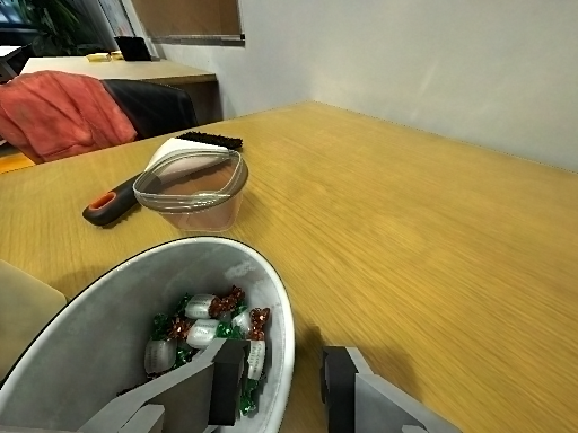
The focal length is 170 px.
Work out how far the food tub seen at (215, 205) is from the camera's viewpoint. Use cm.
That's 18 cm.
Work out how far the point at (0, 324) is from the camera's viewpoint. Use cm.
That's 10 cm.
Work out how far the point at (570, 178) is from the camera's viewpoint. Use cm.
That's 35 cm.
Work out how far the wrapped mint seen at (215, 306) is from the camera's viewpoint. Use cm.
That's 14 cm.
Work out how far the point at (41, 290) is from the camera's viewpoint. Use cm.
That's 13 cm.
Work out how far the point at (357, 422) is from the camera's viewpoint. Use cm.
That's 5 cm.
